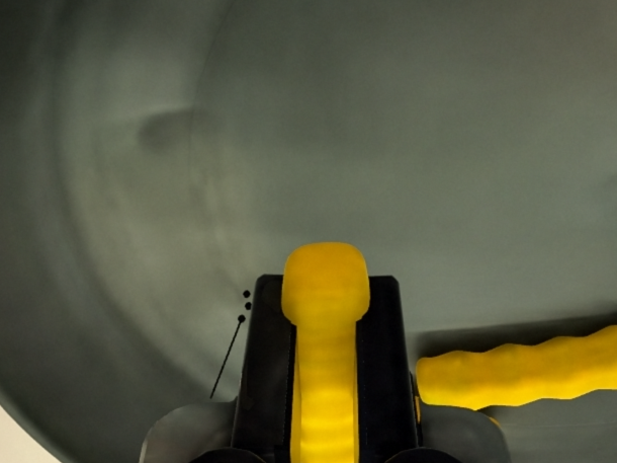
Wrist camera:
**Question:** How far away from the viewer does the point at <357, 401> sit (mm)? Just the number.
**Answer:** 111

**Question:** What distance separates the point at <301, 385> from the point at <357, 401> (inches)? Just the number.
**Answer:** 1.0

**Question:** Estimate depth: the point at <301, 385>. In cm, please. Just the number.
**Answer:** 13.6

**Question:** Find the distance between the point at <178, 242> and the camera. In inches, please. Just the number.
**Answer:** 7.0

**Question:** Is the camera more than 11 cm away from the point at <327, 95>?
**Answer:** yes

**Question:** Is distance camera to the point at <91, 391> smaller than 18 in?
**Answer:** yes

